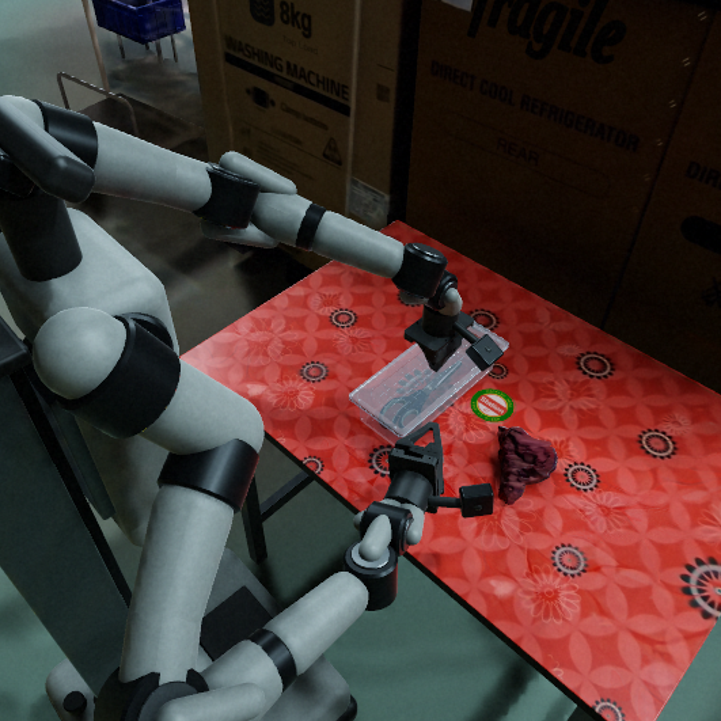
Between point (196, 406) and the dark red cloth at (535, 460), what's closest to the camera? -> point (196, 406)
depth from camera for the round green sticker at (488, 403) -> approximately 1.20 meters
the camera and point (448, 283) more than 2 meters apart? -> no
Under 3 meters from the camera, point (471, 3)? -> yes
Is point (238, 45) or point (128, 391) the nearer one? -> point (128, 391)
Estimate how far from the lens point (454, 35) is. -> approximately 1.51 meters
